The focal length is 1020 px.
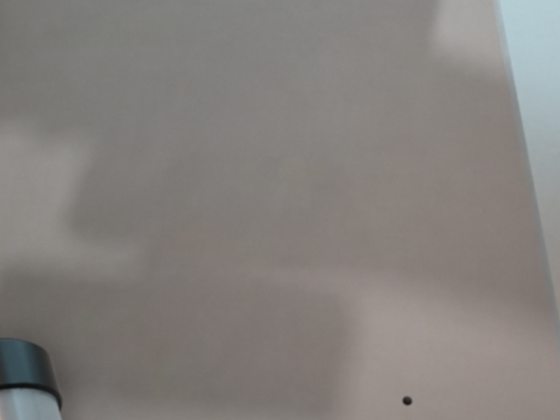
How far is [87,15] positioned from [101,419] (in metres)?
0.142

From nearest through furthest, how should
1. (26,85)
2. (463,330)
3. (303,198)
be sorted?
(463,330) < (303,198) < (26,85)

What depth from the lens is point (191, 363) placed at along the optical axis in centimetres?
27.0

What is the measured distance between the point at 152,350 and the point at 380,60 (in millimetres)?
121

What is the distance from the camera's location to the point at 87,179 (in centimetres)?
30.2

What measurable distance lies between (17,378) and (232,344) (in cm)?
6.4

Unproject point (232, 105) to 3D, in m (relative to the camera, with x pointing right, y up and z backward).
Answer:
(-0.015, 0.032, -0.317)

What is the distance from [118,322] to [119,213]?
35 millimetres

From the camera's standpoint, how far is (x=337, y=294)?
0.924 ft

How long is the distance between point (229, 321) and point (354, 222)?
0.047 meters

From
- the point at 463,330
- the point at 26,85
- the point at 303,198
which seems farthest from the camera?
the point at 26,85

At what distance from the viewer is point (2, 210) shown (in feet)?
0.970

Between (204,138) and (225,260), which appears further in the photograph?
(204,138)

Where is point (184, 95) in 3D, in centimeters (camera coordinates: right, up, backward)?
(-3.0, 3.6, -31.9)

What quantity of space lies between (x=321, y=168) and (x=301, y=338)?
5.6 cm

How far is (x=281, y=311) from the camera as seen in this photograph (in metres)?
0.279

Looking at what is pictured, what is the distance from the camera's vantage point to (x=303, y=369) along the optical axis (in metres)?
0.270

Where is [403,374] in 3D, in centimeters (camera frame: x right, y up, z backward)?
(3.2, -4.3, -26.9)

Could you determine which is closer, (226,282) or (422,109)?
(226,282)

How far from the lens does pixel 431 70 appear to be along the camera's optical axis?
1.064 ft

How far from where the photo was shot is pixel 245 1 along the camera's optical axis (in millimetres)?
340

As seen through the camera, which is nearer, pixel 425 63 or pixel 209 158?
pixel 209 158

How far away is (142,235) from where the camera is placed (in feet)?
0.955
